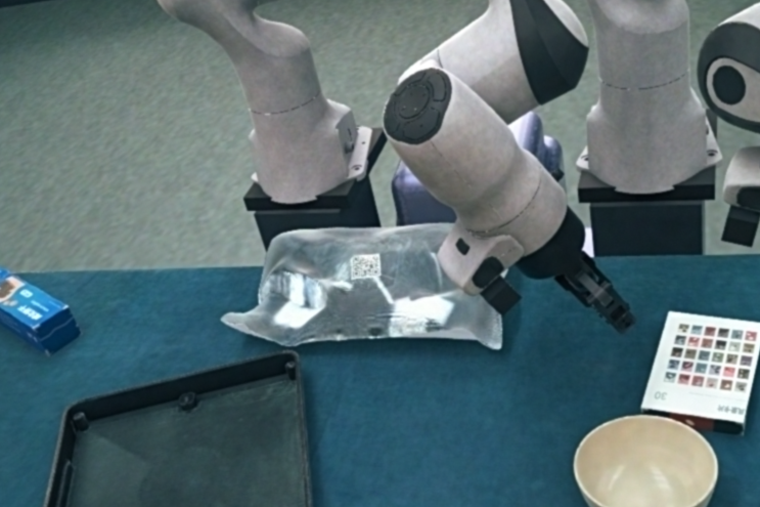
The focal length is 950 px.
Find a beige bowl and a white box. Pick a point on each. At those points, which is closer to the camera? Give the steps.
Beige bowl: pixel (667, 494), depth ≈ 85.2 cm
White box: pixel (711, 349), depth ≈ 96.9 cm
Depths: 85.2 < 96.9
Answer: beige bowl
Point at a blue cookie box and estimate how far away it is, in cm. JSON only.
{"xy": [48, 320], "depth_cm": 124.4}
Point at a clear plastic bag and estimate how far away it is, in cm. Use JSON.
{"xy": [329, 279], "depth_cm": 114.5}
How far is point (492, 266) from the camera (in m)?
0.859
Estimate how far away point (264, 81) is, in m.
1.311
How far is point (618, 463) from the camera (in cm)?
87.6
